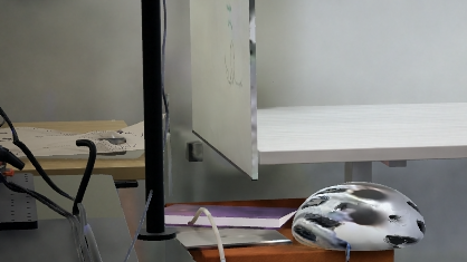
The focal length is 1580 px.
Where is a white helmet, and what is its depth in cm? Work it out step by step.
Pixel: (320, 215)
Endpoints: (294, 237), (414, 203)
Size in pixels = sqrt((414 - 294)^2 + (237 - 203)^2) = 125 px
Actual size ≈ 25.1 cm
Distance from the camera = focal length * actual size / size in pixels = 1580 * 25.1 / 125 = 317.3 cm
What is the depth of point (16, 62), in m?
3.855
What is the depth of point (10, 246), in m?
2.295
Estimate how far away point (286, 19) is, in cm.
398.2
